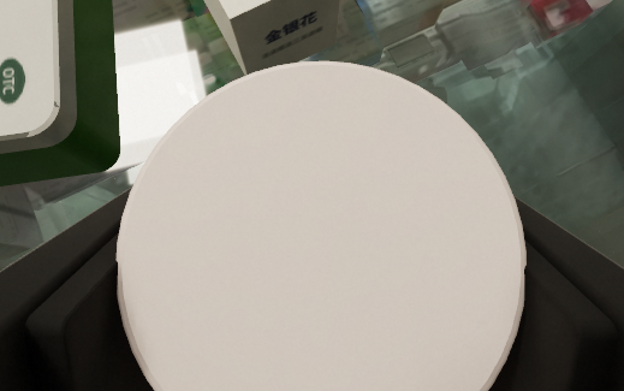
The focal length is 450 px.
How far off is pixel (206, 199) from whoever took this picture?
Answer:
4.5 cm.
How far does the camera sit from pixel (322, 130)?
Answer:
The camera is 4.6 cm from pixel (322, 130).
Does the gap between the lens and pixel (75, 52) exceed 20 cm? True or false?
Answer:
False.
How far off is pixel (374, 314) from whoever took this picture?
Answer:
Estimated at 4.2 cm.
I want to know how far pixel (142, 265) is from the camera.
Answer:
4.3 cm.
